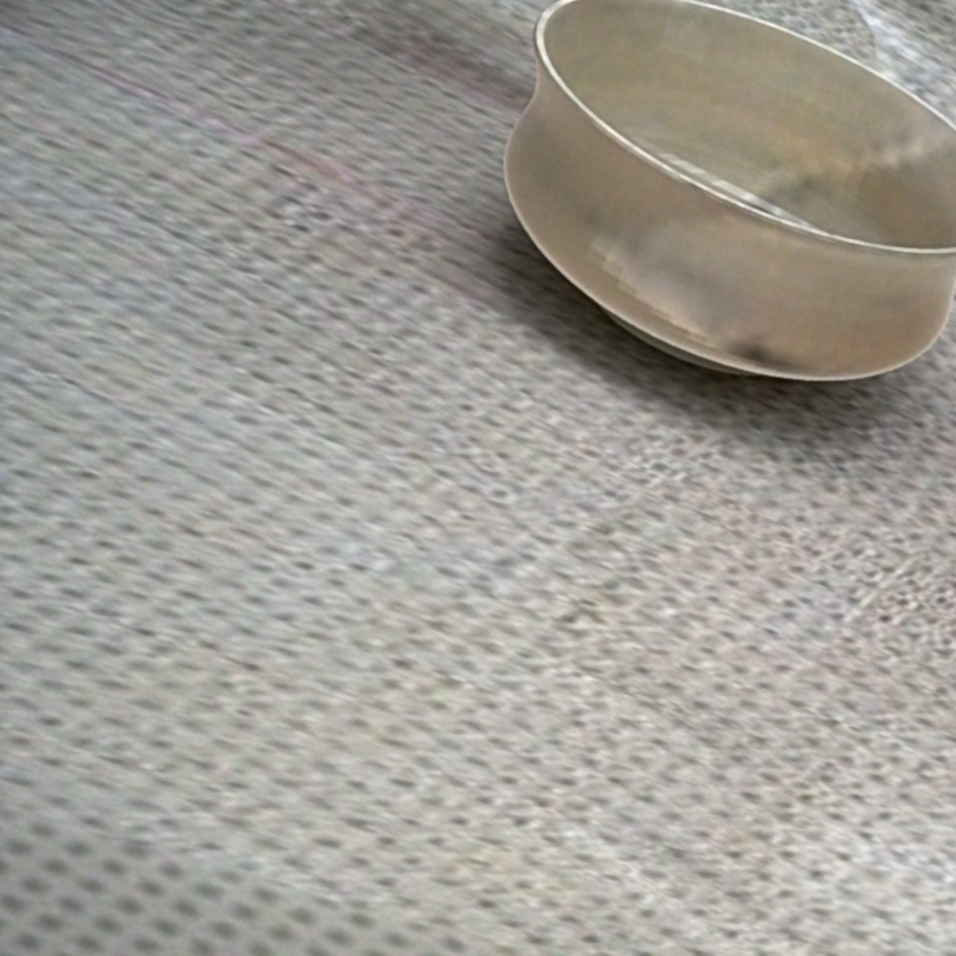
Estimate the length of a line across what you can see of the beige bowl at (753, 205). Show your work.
Real span ~ 10.6 cm
Edge pixels: (528, 104), (954, 290)
Apparent span = sqrt((954 - 528)**2 + (290 - 104)**2) = 465 px
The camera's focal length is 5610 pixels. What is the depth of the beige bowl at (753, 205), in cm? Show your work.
Depth = focal length * real span / apparent span = 5610 * 10.6 / 465 = 127.9 cm
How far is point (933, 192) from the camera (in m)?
1.33
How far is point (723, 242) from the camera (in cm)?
125.4
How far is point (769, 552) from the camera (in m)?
1.23
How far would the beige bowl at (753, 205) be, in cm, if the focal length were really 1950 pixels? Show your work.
Depth = focal length * real span / apparent span = 1950 * 10.6 / 465 = 44.5 cm
